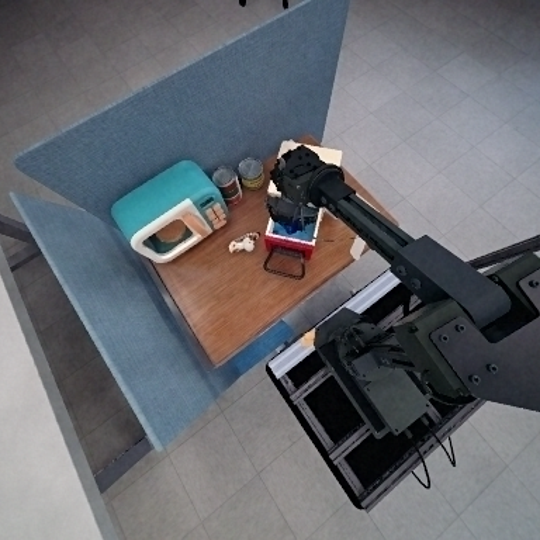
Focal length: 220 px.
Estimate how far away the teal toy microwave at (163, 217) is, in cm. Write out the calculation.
Real size ≈ 20.9 cm
Edges: (128, 241), (213, 184)
Apparent size = √((213 - 128)² + (241 - 184)²) = 102 px
Distance from the camera = focal length · real size / apparent size = 220 · 20.9 / 102 = 45.1 cm
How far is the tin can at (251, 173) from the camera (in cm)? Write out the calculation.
Real size ≈ 8.0 cm
Edges: (248, 159), (256, 189)
Apparent size = √((256 - 248)² + (189 - 159)²) = 31 px
Distance from the camera = focal length · real size / apparent size = 220 · 8.0 / 31 = 56.8 cm
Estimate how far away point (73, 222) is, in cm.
54.5
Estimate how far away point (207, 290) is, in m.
0.552
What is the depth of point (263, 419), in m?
1.052
